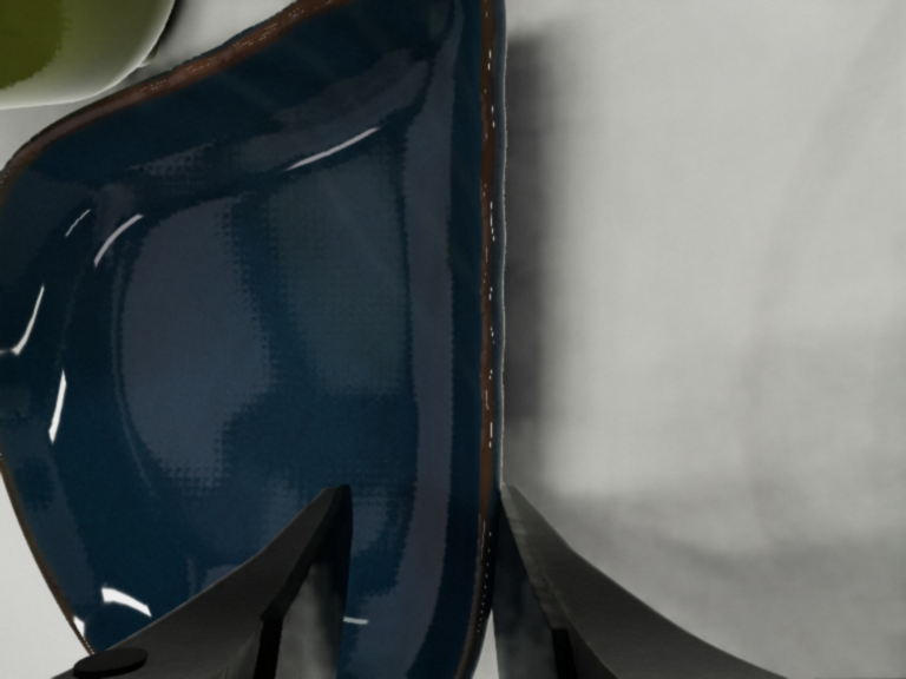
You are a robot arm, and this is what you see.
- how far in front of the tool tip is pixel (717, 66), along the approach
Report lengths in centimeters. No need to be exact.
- around 4 cm
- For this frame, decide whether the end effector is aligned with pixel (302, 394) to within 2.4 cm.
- no
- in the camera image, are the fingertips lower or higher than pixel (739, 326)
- lower
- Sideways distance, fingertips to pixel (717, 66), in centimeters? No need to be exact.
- 5 cm right
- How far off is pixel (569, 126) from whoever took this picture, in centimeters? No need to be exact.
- around 14 cm
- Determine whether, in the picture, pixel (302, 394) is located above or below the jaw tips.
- above
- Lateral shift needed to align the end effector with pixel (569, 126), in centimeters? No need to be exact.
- 3 cm right
